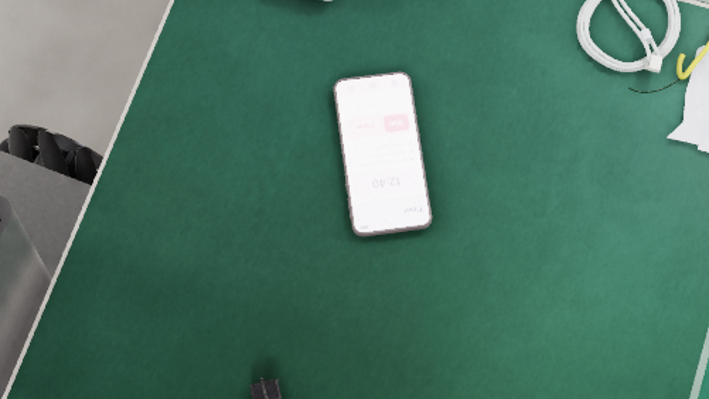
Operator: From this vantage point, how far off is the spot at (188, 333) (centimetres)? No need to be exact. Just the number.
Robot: 169
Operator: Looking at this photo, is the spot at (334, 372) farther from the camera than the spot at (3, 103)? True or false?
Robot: false
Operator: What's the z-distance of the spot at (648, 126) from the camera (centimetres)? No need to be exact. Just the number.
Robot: 175
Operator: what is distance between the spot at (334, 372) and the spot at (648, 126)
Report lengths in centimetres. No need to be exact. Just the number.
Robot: 40
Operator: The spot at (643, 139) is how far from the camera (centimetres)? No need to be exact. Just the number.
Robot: 175
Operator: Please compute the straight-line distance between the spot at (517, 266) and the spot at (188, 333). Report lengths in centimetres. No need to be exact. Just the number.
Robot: 32
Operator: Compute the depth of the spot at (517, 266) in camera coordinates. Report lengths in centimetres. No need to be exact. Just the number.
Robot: 170
